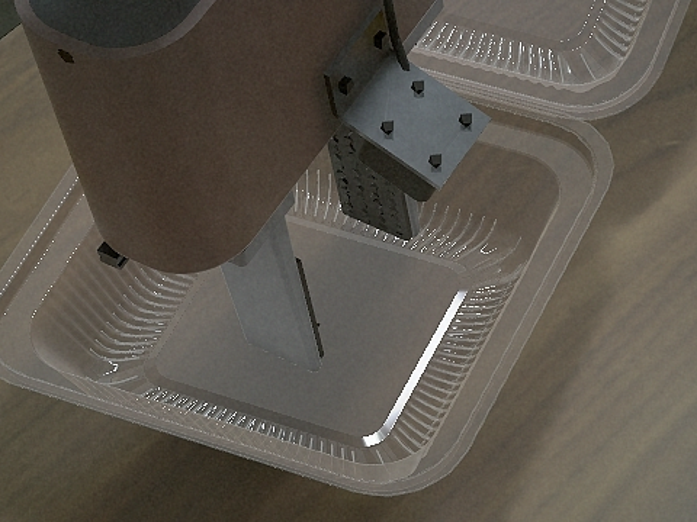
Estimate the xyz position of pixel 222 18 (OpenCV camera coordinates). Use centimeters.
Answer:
(-3.2, -6.1, 80.3)

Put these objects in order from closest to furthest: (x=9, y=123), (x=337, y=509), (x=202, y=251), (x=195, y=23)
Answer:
(x=195, y=23) → (x=202, y=251) → (x=337, y=509) → (x=9, y=123)

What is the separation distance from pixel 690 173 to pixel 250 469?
16.8 cm

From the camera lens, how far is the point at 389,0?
0.87 m

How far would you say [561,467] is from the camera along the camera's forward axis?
3.078ft

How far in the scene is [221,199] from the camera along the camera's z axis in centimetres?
84.4

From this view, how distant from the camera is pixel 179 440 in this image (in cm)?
96.3

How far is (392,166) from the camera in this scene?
0.88 meters

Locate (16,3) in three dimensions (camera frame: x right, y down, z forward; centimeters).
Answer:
(-8.3, -6.5, 80.5)

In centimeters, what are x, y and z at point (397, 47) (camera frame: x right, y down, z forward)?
(1.3, -5.9, 88.3)

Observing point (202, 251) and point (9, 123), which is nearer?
point (202, 251)

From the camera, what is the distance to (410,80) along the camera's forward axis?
88.4 centimetres

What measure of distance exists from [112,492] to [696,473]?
17.3cm

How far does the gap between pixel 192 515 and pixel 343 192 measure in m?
0.11

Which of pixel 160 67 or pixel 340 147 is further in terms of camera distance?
pixel 340 147

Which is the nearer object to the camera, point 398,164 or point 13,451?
point 398,164

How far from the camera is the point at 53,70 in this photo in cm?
80.7

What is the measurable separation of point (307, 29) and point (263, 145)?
0.03 meters

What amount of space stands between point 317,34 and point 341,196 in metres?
0.14

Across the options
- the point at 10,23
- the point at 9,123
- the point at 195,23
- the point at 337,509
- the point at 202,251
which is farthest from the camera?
the point at 10,23

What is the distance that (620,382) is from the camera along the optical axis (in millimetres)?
953

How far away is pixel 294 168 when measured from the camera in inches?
34.34

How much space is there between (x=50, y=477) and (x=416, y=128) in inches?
6.69
